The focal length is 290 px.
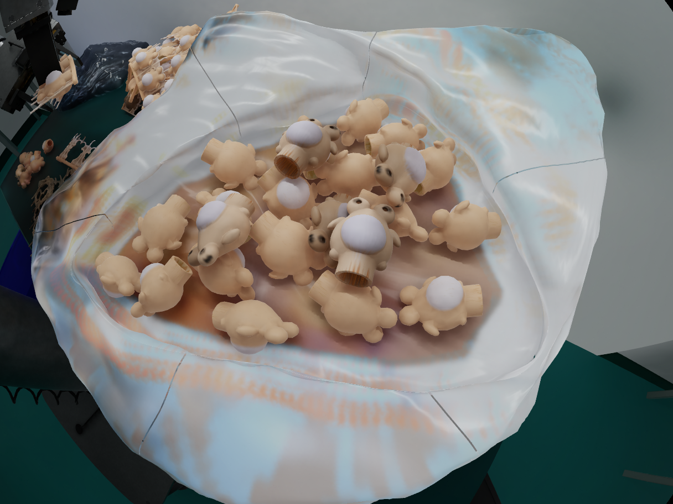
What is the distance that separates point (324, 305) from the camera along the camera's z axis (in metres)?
0.15

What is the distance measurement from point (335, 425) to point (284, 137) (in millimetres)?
150

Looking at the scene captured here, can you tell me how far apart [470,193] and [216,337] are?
0.628 feet

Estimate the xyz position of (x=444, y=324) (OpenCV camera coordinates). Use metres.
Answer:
(0.055, 0.037, 0.137)

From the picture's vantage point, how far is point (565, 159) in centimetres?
13.7

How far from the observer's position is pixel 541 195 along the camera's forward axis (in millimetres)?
136

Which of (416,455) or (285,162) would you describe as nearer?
(416,455)

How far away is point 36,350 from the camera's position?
242mm

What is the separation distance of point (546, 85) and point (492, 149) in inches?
3.09

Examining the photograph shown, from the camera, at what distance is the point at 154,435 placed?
106 millimetres

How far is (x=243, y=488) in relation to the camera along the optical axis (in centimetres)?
9.6

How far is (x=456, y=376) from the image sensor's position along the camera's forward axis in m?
0.15

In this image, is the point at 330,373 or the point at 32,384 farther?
the point at 32,384

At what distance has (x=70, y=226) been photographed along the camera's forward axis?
155mm

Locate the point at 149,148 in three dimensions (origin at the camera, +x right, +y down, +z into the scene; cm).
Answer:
(-14.4, -8.0, 18.1)

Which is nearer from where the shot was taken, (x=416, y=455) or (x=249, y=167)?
(x=416, y=455)

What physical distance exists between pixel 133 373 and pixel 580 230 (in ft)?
0.84
